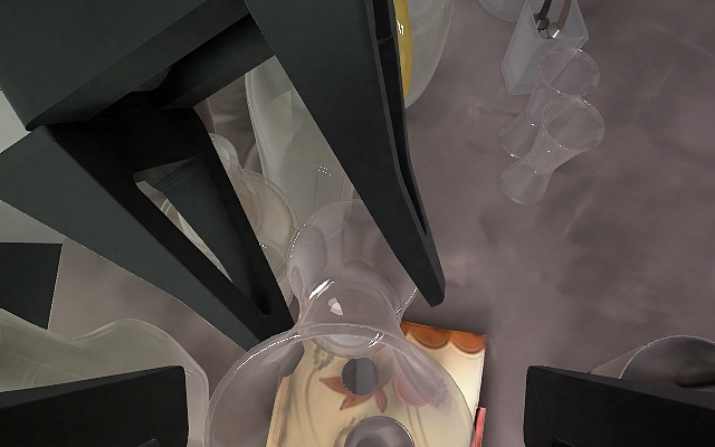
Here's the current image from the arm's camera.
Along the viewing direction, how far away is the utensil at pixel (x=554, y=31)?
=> 50.4 cm.
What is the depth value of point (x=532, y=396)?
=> 10.1 cm.
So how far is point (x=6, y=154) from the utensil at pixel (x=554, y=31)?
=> 47.9 cm.
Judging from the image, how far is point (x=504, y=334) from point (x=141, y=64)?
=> 42.1 cm.
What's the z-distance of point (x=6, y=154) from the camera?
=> 11.3 cm.
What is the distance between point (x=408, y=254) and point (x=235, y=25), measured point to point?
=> 7.3 cm.
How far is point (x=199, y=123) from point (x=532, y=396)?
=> 12.0 cm.
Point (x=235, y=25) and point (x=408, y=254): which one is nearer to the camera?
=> Point (x=408, y=254).
